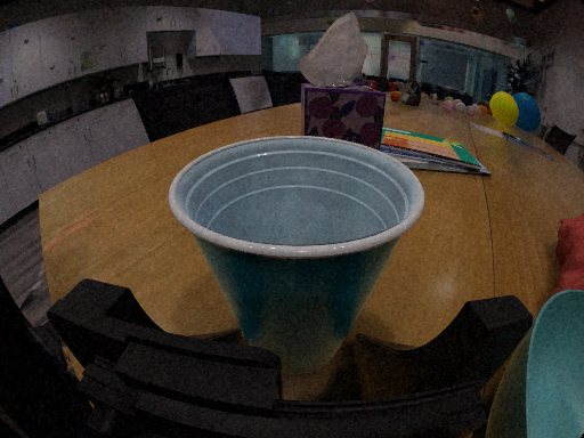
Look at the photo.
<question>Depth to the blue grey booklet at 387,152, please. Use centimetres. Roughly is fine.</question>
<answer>approx. 44 centimetres</answer>
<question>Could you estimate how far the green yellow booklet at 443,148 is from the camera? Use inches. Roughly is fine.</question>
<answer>approx. 18 inches</answer>
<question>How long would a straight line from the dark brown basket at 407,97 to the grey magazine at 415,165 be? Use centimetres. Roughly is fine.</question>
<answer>approx. 113 centimetres</answer>
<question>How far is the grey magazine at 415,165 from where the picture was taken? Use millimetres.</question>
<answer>approx. 403 millimetres</answer>
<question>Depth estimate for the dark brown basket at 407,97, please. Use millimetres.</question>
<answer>approx. 1236 millimetres</answer>
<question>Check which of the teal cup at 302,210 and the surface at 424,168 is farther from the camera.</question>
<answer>the surface at 424,168</answer>
